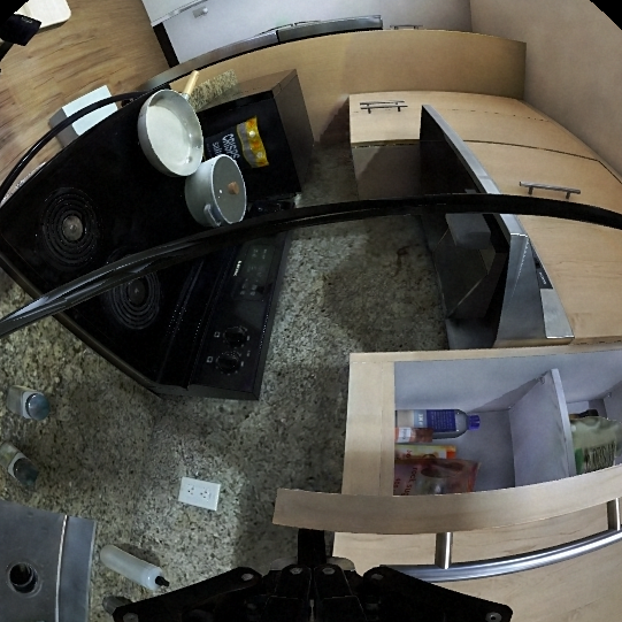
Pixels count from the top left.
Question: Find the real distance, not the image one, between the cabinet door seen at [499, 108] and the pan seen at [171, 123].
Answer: 140.9 cm

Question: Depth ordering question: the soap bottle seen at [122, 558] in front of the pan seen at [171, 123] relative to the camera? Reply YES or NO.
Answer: YES

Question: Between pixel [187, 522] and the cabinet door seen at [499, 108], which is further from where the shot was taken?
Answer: The cabinet door seen at [499, 108]

